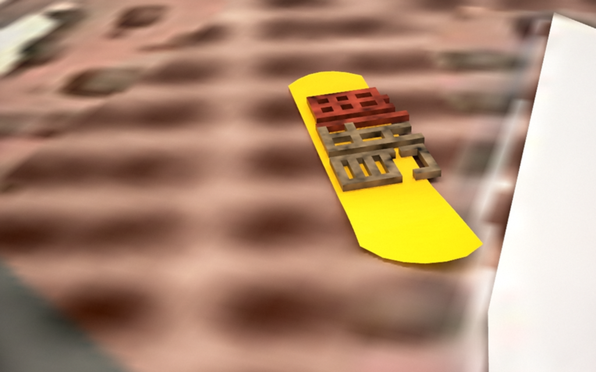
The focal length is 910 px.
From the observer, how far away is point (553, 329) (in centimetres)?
18.4

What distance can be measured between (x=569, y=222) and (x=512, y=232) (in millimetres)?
14

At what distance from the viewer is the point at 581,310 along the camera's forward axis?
0.188 meters

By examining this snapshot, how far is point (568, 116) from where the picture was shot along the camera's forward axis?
10.22 inches

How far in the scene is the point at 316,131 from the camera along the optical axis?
0.867 ft

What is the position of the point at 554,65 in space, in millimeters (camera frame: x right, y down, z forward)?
(82, -39, 289)

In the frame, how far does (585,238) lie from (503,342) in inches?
1.66

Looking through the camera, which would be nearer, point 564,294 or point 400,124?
point 564,294

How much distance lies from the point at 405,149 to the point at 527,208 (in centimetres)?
4.1

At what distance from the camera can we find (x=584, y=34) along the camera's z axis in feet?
1.013

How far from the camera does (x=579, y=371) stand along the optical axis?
17.3 centimetres

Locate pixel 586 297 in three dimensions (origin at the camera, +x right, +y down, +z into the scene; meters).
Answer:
(0.061, 0.024, 0.191)

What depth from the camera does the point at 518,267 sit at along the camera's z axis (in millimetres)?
202

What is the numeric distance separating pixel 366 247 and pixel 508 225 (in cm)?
3.4

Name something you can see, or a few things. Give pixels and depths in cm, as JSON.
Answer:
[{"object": "yellow strip", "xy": [421, 228], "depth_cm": 21.5}]

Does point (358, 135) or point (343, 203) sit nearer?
point (343, 203)

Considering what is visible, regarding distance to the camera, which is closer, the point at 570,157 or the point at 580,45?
the point at 570,157

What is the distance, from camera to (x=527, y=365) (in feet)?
0.576
